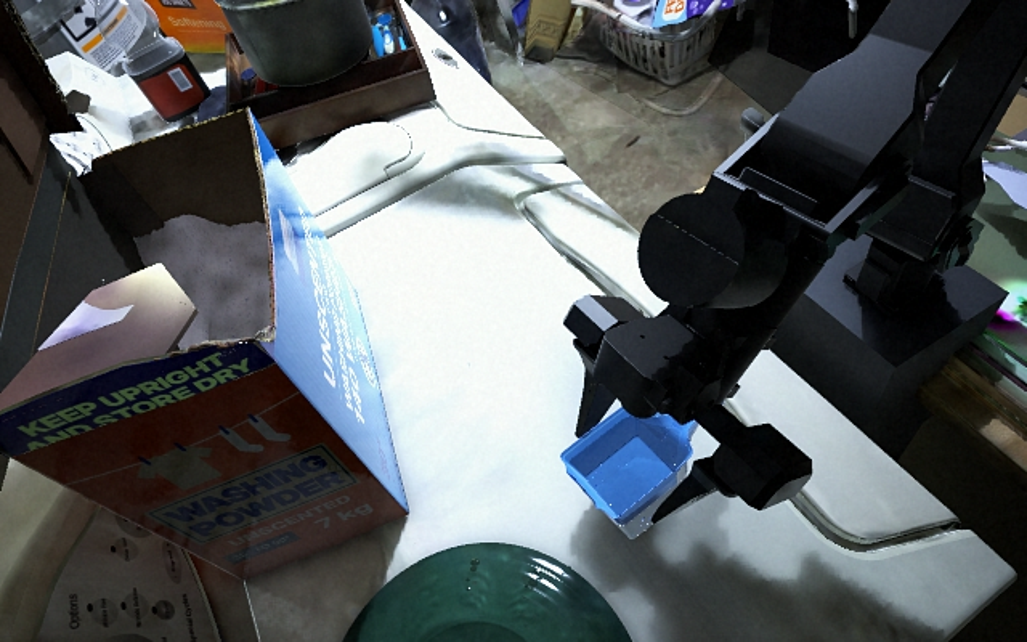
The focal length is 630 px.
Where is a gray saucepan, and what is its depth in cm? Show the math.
Location: (291, 34)
Opposite edges: (242, 48), (372, 37)
Span in pixels = √((372 - 242)² + (48 - 37)²) = 130 px
Physical span ≈ 17.8 cm
Distance from the camera = focal length × physical span / span in pixels = 630 × 17.8 / 130 = 86.3 cm
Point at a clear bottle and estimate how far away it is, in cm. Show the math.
Location: (159, 68)
Opposite edges: (125, 71), (171, 37)
Span in pixels = √((171 - 125)² + (71 - 37)²) = 57 px
Physical span ≈ 9.2 cm
Distance from the camera = focal length × physical span / span in pixels = 630 × 9.2 / 57 = 101.7 cm
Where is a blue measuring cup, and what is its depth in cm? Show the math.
Location: (594, 461)
Opposite edges: (607, 417), (664, 487)
Span in pixels = √((664 - 607)² + (487 - 417)²) = 90 px
Physical span ≈ 6.5 cm
Distance from the camera = focal length × physical span / span in pixels = 630 × 6.5 / 90 = 45.5 cm
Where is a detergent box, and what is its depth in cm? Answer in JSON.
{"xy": [246, 352], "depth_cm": 34.7}
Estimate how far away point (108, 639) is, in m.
0.43
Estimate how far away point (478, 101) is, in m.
0.98
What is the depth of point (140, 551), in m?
0.49
